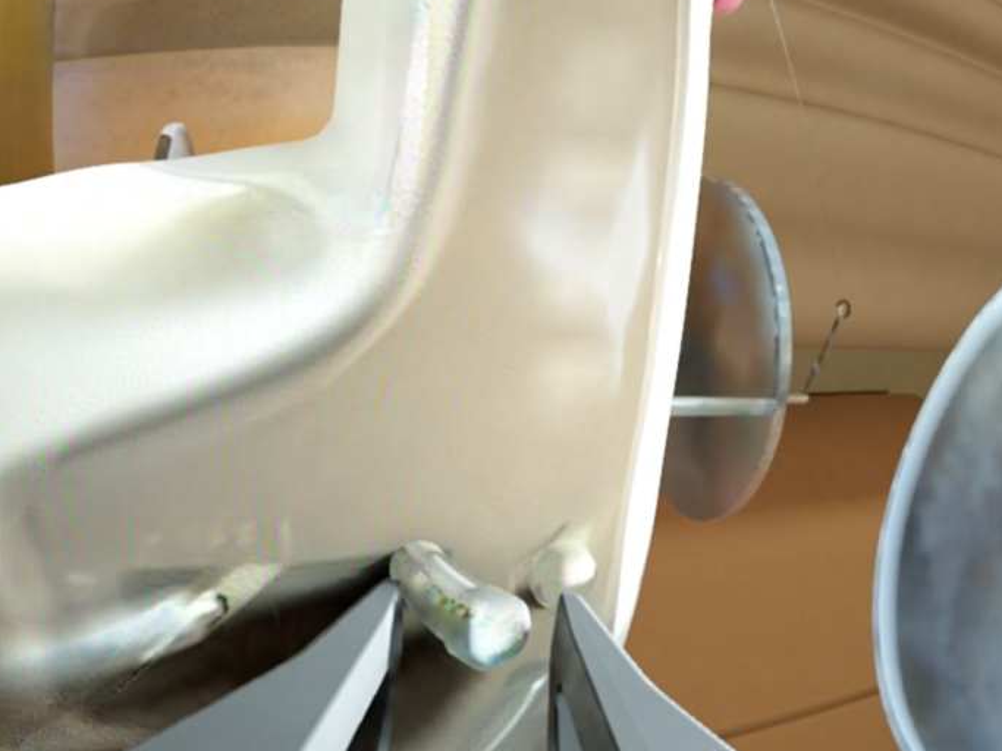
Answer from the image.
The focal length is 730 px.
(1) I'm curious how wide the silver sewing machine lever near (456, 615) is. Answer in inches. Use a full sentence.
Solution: The estimated width of the silver sewing machine lever near (456, 615) is 0.4 in.
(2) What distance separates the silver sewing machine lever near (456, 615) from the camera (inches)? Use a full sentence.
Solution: Relative to the camera, the silver sewing machine lever near (456, 615) sits at a depth of 3.8 in.
